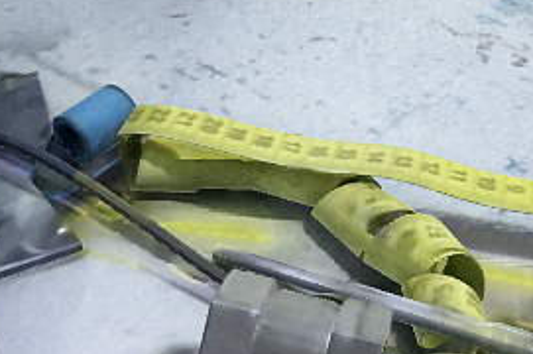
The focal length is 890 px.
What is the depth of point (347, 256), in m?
0.318
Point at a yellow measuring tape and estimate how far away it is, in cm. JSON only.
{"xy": [380, 235], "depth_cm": 29.6}
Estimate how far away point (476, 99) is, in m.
0.385
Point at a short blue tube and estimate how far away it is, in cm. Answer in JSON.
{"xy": [85, 128], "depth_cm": 33.6}
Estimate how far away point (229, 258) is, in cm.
30.7
